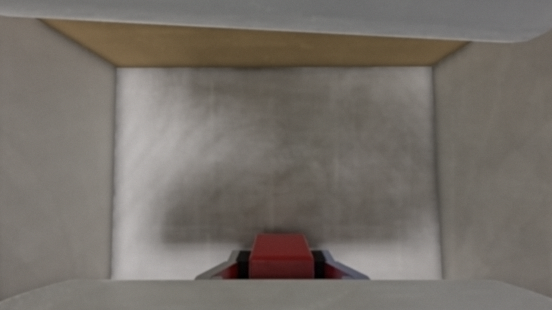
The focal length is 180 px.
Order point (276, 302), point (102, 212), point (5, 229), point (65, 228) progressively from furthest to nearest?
point (102, 212)
point (65, 228)
point (5, 229)
point (276, 302)

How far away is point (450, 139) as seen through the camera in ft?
0.457

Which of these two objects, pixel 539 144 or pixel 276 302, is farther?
pixel 539 144

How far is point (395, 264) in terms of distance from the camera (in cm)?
14.8

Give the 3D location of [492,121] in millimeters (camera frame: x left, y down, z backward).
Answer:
(-133, -21, -112)

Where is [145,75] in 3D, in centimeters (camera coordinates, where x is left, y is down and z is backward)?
(10.9, -6.6, -15.2)

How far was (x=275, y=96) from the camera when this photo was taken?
0.152m

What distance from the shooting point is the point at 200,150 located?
15.0 cm

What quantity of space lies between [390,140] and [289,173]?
0.292ft

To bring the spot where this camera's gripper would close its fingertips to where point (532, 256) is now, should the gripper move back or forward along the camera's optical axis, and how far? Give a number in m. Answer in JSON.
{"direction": "back", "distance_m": 0.031}

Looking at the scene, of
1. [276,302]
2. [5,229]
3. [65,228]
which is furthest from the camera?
[65,228]

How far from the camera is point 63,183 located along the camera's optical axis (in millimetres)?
112

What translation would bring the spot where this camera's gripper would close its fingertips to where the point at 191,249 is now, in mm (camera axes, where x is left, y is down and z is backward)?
(70, 3, -20)

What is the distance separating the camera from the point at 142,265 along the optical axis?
145 millimetres

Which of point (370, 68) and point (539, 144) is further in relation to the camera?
point (370, 68)

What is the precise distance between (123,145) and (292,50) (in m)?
0.153

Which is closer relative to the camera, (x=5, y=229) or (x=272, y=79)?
(x=5, y=229)

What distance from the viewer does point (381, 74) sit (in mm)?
154

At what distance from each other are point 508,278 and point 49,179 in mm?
271

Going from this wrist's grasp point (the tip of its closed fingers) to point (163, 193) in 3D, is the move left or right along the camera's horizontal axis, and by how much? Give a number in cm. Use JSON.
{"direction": "left", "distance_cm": 9.4}

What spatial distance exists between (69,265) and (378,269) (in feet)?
0.711

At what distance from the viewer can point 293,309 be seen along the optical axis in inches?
2.39

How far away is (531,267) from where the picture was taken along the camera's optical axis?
96 millimetres

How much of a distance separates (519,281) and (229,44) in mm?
221

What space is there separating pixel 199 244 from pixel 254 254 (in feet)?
0.217

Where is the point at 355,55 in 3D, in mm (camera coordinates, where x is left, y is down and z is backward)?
(-60, -75, -138)

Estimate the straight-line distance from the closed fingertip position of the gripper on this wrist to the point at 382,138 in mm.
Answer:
124
